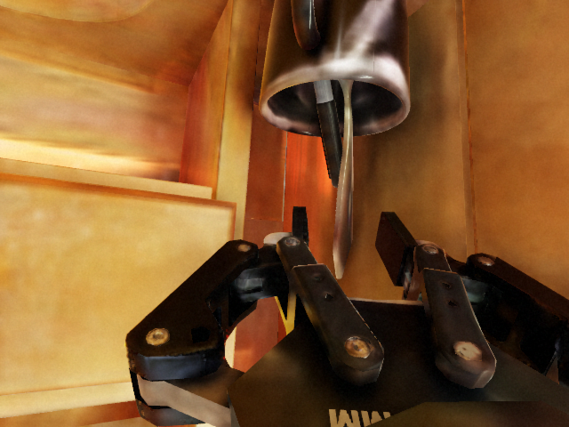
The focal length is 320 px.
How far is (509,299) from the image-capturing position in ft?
0.378

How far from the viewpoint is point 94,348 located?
0.428ft

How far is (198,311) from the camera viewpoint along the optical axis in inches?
3.46

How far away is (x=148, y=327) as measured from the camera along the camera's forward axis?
82 mm

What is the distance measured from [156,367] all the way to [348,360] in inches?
1.75

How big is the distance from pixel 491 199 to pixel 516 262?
0.032 m

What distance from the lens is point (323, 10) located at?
0.141m

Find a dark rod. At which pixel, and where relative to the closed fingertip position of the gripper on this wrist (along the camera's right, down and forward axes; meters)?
[331,115], offset (-0.001, -0.066, 0.023)

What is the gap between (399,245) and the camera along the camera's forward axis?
0.140 metres

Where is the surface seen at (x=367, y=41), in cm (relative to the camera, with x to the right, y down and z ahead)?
(3.5, -7.3, 13.6)

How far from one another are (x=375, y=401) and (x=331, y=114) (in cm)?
16.3

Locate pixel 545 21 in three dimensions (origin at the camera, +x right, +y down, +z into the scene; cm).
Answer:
(11.9, -8.7, 14.7)

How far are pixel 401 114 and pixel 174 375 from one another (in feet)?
0.515

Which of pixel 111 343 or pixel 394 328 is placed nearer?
pixel 394 328

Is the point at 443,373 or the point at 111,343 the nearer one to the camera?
the point at 443,373

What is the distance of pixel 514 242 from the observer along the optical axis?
0.149 meters

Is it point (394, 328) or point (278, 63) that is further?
point (278, 63)

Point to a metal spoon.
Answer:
(342,205)

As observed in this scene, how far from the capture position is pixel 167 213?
147 millimetres
